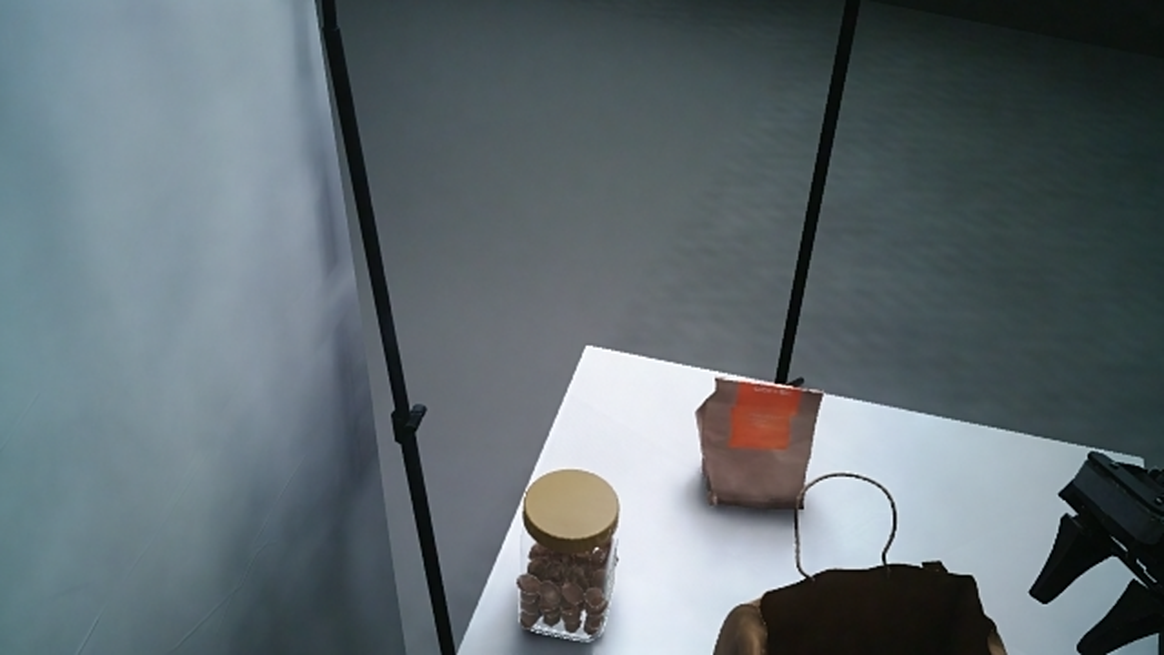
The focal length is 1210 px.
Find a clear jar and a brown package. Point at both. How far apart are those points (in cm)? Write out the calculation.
Clear jar: at (562, 597), depth ≈ 119.7 cm
Brown package: at (766, 444), depth ≈ 133.9 cm
Offset across the image ≈ 26.1 cm
Depth offset = 133.9 - 119.7 = 14.2 cm
Distance = √(offset across the image² + depth offset²) = √(26.1² + 14.2²) = 29.7 cm
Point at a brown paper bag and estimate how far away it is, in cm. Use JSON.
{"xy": [917, 606], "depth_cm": 103.5}
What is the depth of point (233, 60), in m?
1.114
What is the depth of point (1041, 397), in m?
2.694
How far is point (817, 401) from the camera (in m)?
1.316
